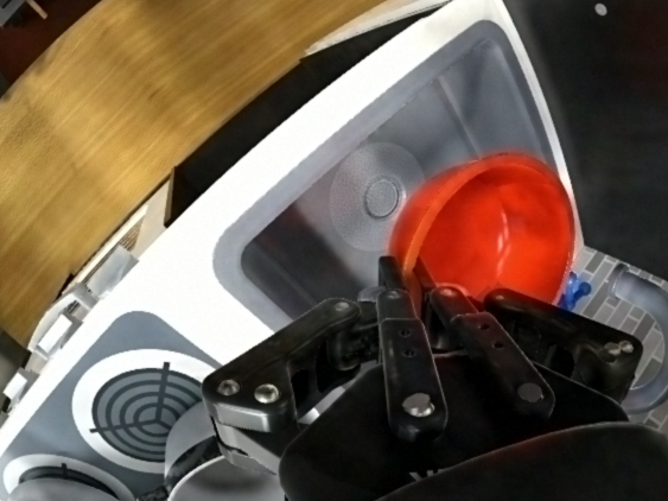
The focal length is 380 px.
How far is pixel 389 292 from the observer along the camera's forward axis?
0.127 m

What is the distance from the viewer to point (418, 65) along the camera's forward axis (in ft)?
0.660

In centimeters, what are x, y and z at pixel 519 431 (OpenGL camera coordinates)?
(4.0, -3.9, -6.7)

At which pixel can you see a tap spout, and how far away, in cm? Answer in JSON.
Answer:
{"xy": [648, 303], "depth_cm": 16.4}

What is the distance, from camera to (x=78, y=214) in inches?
22.99

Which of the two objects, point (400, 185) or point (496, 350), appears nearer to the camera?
point (496, 350)

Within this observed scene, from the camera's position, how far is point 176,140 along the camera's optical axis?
24.34 inches

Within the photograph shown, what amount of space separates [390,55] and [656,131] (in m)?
0.188

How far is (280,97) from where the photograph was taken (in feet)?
2.005

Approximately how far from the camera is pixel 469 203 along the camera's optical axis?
21.3 cm

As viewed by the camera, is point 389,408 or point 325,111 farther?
point 325,111

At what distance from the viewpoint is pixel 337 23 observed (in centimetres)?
65.4

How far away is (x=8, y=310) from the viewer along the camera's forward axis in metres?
0.567

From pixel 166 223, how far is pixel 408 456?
0.260 metres

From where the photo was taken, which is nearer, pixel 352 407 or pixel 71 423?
pixel 352 407

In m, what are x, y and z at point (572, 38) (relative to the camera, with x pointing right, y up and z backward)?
(0.160, 0.140, -0.187)

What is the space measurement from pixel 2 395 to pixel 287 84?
0.882 meters

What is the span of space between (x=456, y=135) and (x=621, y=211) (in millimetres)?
168
